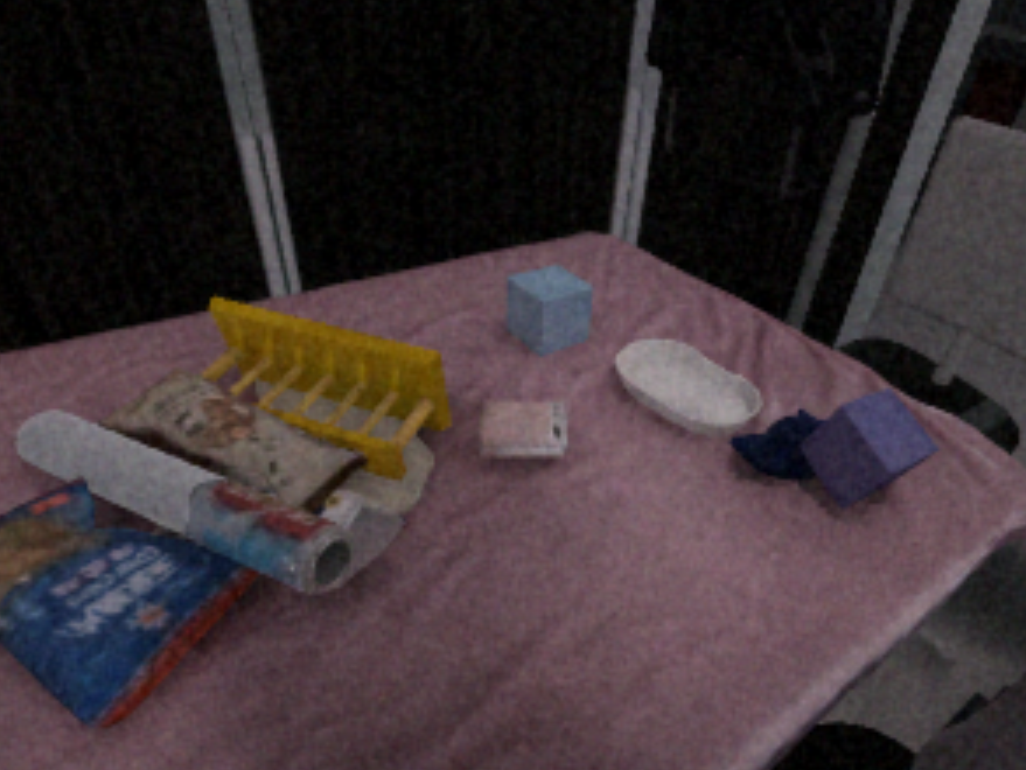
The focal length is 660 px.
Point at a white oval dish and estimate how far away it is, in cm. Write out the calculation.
Position in the image: (709, 390)
Endpoints: (621, 350), (745, 421)
Size in the image = √((745 − 621)² + (421 − 350)²) = 143 px
Actual size ≈ 16.1 cm
Distance from the camera = focal length × actual size / size in the image = 660 × 16.1 / 143 = 74.3 cm
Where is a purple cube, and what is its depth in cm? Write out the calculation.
Position in the image: (870, 456)
Endpoints: (819, 478), (909, 413)
Size in the image = √((909 − 819)² + (478 − 413)²) = 111 px
Actual size ≈ 9.6 cm
Distance from the camera = focal length × actual size / size in the image = 660 × 9.6 / 111 = 57.1 cm
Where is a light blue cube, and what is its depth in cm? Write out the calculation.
Position in the image: (534, 302)
Endpoints: (549, 266), (549, 353)
Size in the image = 353 − 266 = 87 px
Actual size ≈ 10.3 cm
Distance from the camera = focal length × actual size / size in the image = 660 × 10.3 / 87 = 78.1 cm
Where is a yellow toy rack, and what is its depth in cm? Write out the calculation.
Position in the image: (285, 365)
Endpoints: (210, 364), (451, 424)
Size in the image = √((451 − 210)² + (424 − 364)²) = 248 px
Actual size ≈ 22.3 cm
Distance from the camera = focal length × actual size / size in the image = 660 × 22.3 / 248 = 59.3 cm
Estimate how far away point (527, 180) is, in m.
1.21
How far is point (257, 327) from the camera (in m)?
0.59
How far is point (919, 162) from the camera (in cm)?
160.2
